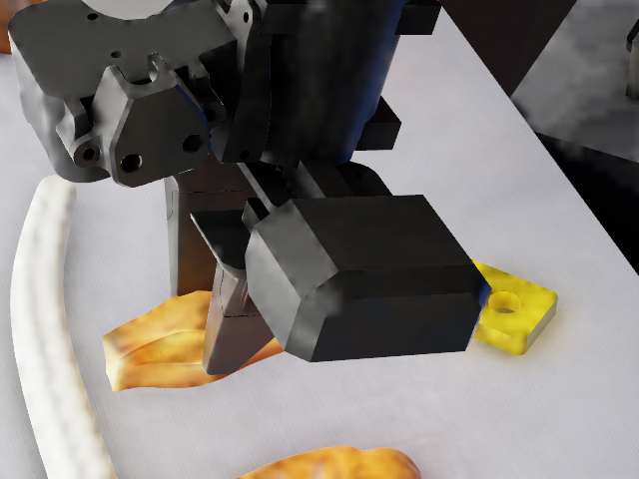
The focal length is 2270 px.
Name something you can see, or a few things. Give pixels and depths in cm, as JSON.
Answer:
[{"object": "green onion", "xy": [64, 447], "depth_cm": 72.5}]

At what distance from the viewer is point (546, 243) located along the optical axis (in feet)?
2.739

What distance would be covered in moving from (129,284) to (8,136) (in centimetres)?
10.0

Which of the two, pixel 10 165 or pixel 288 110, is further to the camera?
pixel 10 165

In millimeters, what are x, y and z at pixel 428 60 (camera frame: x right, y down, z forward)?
(44, -73, 920)

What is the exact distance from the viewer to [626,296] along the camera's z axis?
81.4cm

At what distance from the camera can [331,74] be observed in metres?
0.650

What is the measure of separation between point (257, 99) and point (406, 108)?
0.846 feet

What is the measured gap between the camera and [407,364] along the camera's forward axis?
2.576ft

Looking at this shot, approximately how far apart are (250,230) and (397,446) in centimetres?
11.8

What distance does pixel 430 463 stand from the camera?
750 millimetres

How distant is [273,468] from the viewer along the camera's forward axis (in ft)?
2.374

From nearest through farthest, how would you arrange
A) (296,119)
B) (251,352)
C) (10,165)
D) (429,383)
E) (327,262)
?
1. (327,262)
2. (296,119)
3. (251,352)
4. (429,383)
5. (10,165)

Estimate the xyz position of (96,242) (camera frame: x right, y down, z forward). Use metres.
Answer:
(-0.082, 0.001, 0.831)

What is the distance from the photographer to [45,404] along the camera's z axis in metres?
0.740

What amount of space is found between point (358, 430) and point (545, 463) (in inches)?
2.49

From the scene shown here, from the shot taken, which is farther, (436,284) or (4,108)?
(4,108)

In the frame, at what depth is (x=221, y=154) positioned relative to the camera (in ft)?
2.139
